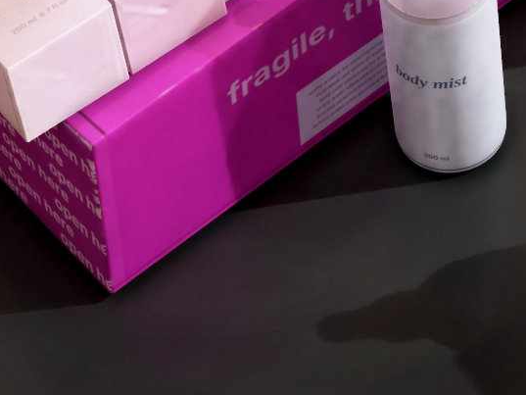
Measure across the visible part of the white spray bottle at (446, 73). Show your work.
True span ≈ 5.2 cm
Edge pixels: (388, 80), (502, 67)
Span in the image = √((502 − 388)² + (80 − 67)²) = 115 px
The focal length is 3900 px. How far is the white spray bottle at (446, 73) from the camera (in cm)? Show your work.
Depth = focal length × true span / span in the image = 3900 × 5.2 / 115 = 176.3 cm
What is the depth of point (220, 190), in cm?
179.4
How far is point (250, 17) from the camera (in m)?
1.738
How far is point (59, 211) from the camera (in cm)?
178.8
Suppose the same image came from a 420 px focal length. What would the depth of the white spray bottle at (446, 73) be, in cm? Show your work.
Depth = focal length × true span / span in the image = 420 × 5.2 / 115 = 19.0 cm
